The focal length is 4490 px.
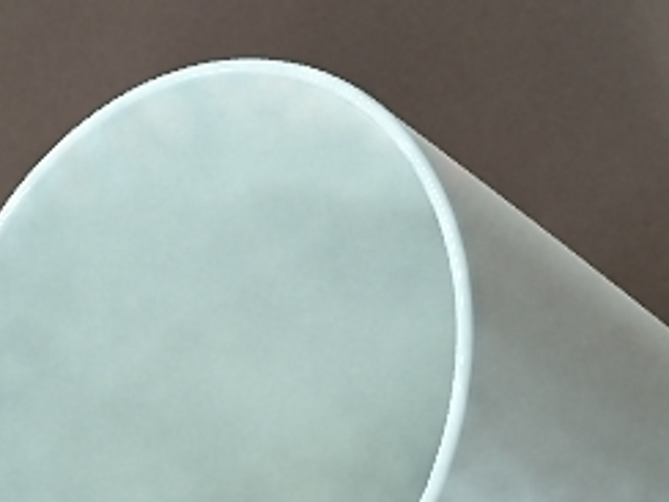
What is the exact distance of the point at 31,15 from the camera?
647mm

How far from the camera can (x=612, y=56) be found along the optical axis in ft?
1.91

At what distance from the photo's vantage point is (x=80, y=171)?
0.52 m

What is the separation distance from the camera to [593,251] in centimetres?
57.6

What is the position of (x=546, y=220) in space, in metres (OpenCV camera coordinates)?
(0.028, -0.004, 0.582)

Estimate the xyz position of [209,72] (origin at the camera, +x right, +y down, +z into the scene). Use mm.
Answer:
(-14, -20, 510)

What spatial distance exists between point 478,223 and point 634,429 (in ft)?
0.12

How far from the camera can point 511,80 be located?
592mm

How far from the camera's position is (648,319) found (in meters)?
0.54

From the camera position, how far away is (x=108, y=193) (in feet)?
1.73

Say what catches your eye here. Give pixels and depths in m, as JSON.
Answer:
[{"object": "white cup", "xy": [226, 327], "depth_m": 0.549}]

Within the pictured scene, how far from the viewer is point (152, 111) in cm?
51.8
